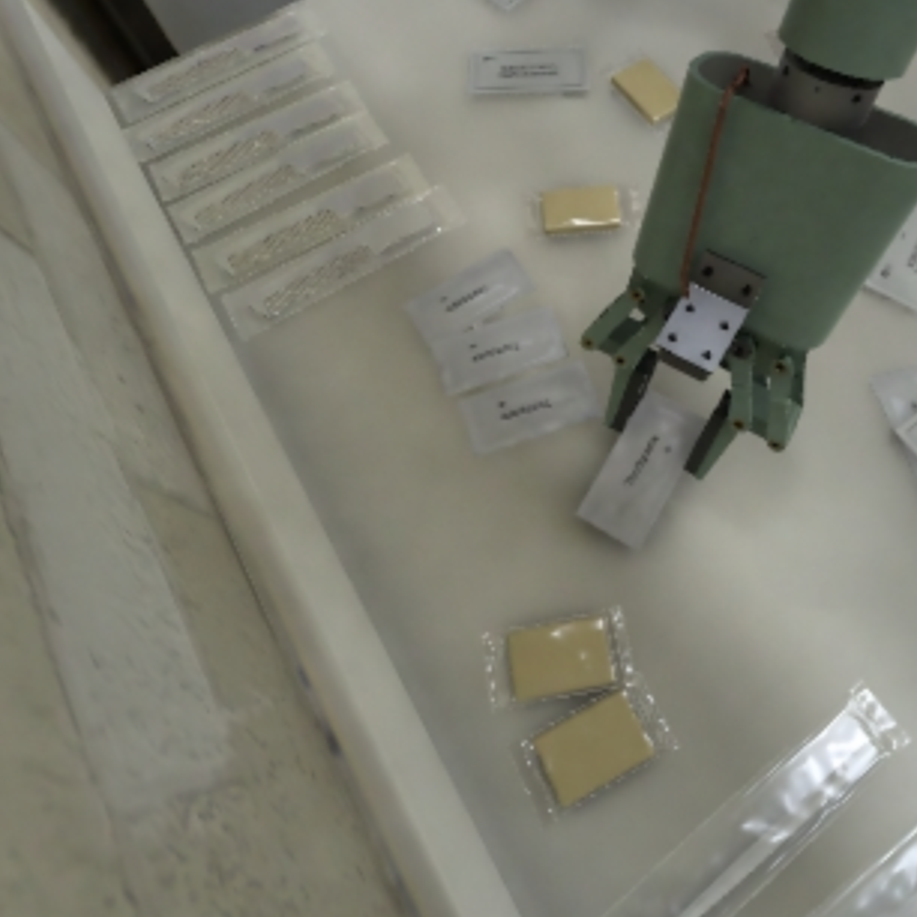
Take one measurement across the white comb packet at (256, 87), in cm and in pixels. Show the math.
True span ≈ 16.4 cm
Edge pixels: (132, 146), (326, 55)
Apparent span = √((326 - 132)² + (146 - 55)²) = 214 px
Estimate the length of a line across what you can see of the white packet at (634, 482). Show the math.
True span ≈ 8.3 cm
Edge pixels: (606, 533), (679, 405)
Apparent span = √((679 - 606)² + (533 - 405)²) = 147 px
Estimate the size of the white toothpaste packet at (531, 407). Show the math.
True span ≈ 8.2 cm
Edge pixels: (467, 428), (593, 387)
Apparent span = √((593 - 467)² + (428 - 387)²) = 133 px
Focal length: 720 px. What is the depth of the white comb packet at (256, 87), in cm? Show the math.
Depth = focal length · true span / apparent span = 720 · 16.4 / 214 = 55.2 cm
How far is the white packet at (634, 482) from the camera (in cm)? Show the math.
Depth = focal length · true span / apparent span = 720 · 8.3 / 147 = 40.7 cm
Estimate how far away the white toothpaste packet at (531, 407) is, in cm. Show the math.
Depth = focal length · true span / apparent span = 720 · 8.2 / 133 = 44.4 cm
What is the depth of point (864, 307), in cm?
46.4
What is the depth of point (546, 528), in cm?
41.7
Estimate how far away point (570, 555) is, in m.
0.41
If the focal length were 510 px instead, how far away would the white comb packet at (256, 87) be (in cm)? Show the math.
Depth = focal length · true span / apparent span = 510 · 16.4 / 214 = 39.1 cm
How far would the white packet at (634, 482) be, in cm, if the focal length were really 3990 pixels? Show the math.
Depth = focal length · true span / apparent span = 3990 · 8.3 / 147 = 225.3 cm
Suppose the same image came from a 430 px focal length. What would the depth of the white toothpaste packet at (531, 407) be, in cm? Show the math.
Depth = focal length · true span / apparent span = 430 · 8.2 / 133 = 26.5 cm
